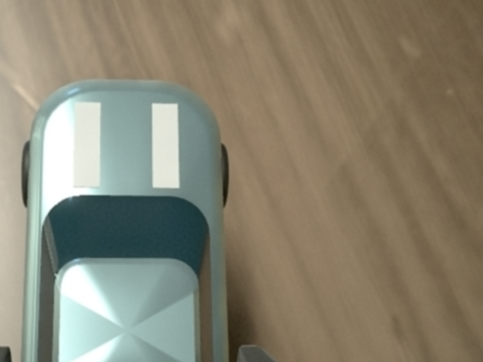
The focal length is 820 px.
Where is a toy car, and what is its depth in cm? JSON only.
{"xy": [142, 336], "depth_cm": 10.9}
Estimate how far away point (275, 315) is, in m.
0.166
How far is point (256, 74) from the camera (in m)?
0.183
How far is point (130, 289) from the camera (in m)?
0.111
